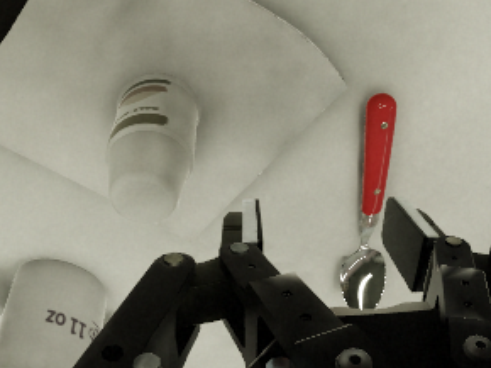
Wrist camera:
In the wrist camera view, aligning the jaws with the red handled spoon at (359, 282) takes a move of 63 mm to the right and 113 mm down.
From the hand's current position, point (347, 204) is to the right.
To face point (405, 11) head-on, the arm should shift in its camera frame up.
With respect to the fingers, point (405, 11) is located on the right.
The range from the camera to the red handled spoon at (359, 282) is 320 mm.
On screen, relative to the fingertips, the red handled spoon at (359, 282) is lower.
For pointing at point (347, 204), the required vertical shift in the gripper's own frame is down.
